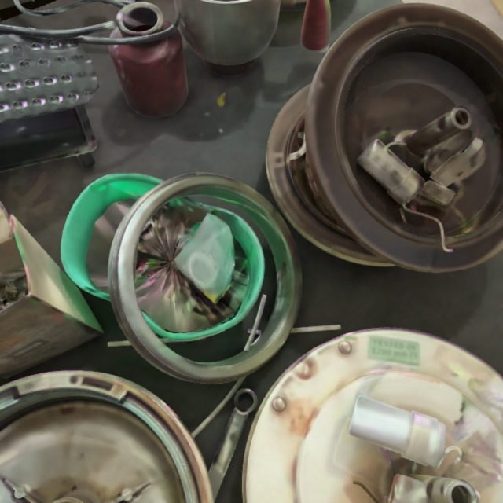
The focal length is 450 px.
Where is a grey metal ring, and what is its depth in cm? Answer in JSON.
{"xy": [280, 317], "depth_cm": 36.3}
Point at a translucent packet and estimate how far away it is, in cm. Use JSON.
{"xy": [209, 271], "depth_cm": 33.2}
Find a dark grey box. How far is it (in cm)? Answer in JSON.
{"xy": [44, 93], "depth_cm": 33.8}
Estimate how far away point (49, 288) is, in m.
0.284
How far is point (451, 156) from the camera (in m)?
0.327
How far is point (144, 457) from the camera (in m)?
0.326
